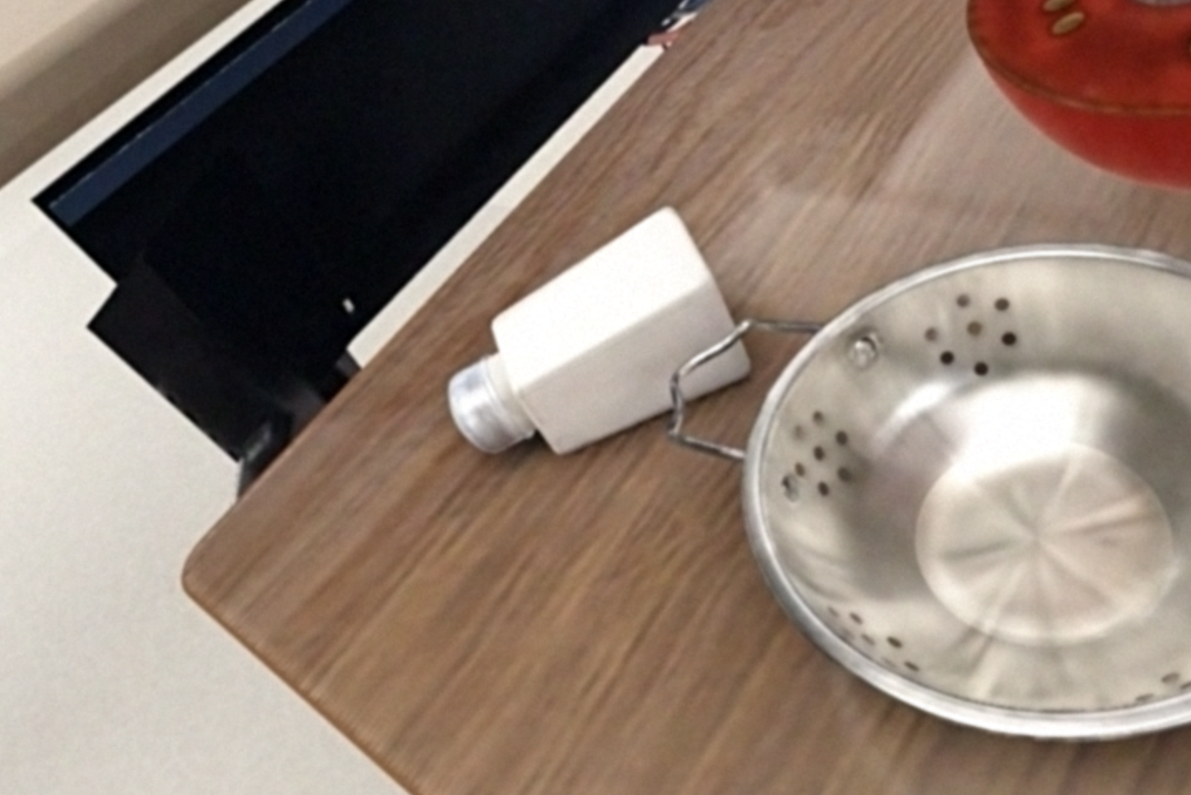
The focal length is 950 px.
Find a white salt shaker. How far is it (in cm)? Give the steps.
Position in the image: (597, 364)
Edges: (468, 438), (713, 278)
Span in pixels = √((713 − 468)² + (438 − 278)²) = 293 px
Real span ≈ 7.5 cm
Distance from the camera = focal length × real span ÷ span in pixels = 950 × 7.5 ÷ 293 = 24.3 cm
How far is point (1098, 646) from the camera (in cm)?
16.2
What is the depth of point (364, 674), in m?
0.226
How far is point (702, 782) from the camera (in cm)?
17.9
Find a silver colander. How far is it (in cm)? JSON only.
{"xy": [1171, 437], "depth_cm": 17.9}
